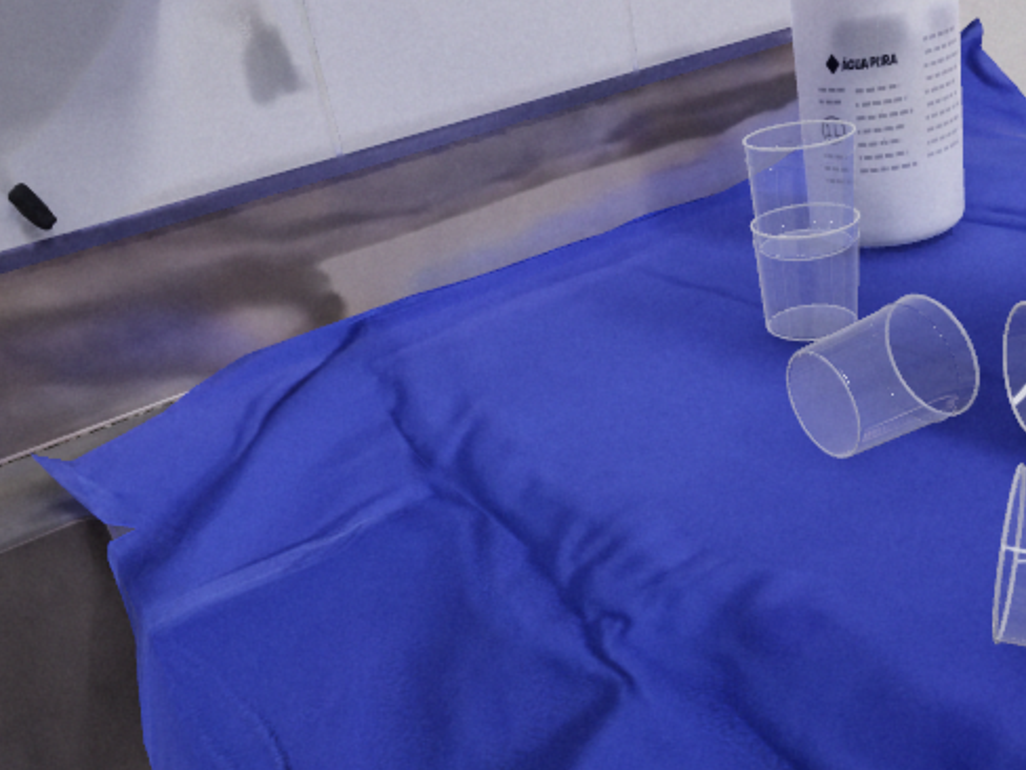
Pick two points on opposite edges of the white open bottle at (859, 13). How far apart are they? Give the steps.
Real size ≈ 8.4 cm
Edges: (790, 17), (958, 8)
Size in pixels = sqrt((958 - 790)^2 + (17 - 8)^2) = 168 px
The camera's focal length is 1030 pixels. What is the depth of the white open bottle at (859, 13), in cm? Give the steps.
Distance from the camera = focal length * real size / size in pixels = 1030 * 8.4 / 168 = 51.5 cm
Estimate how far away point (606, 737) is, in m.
0.282
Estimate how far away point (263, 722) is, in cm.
31.0
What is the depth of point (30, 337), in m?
0.513
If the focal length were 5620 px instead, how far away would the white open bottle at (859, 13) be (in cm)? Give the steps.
Distance from the camera = focal length * real size / size in pixels = 5620 * 8.4 / 168 = 281.0 cm
